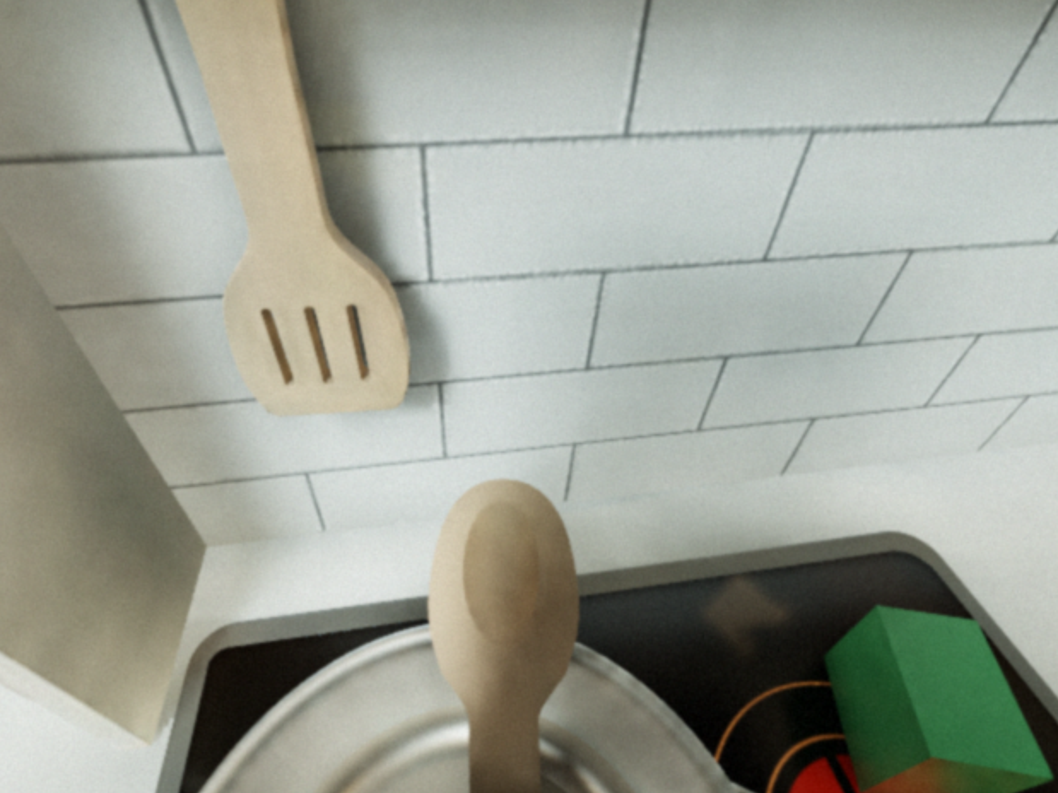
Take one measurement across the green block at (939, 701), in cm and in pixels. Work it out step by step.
Physical span ≈ 4.5 cm
Opposite edges: (844, 735), (1004, 678)
Span in pixels = sqrt((1004 - 844)^2 + (735 - 678)^2) = 170 px
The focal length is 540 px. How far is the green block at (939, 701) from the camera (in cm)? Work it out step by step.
Distance from the camera = focal length * physical span / span in pixels = 540 * 4.5 / 170 = 14.3 cm
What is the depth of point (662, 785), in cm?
13.2
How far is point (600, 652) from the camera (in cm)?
18.3
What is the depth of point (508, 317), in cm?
16.2
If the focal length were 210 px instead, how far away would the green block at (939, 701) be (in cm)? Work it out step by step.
Distance from the camera = focal length * physical span / span in pixels = 210 * 4.5 / 170 = 5.6 cm
